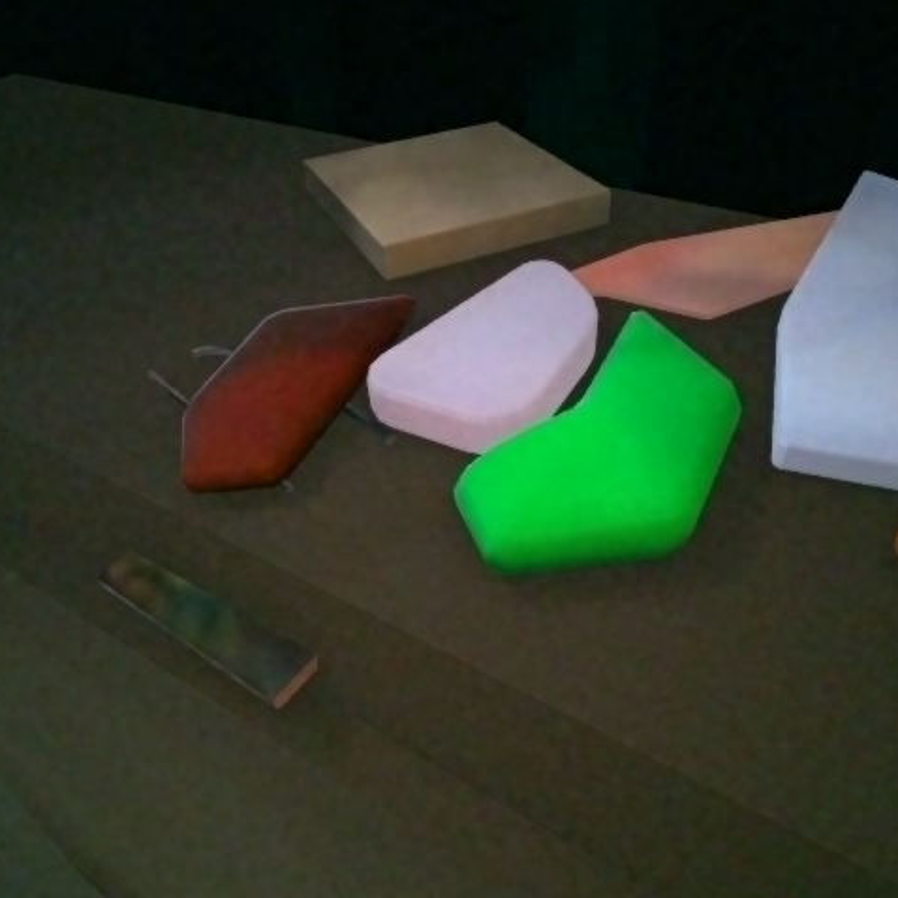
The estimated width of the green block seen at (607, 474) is 0.033 meters.
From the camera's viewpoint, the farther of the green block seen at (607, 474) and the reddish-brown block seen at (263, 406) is the reddish-brown block.
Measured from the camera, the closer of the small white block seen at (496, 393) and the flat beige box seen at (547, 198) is the small white block.
